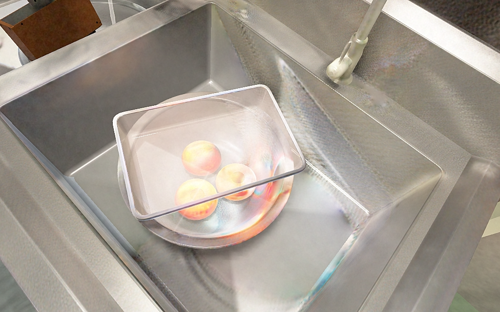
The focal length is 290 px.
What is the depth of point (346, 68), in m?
0.449
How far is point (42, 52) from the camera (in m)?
0.548
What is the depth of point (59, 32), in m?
0.561
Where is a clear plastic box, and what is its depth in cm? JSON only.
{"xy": [243, 144], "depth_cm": 55.4}
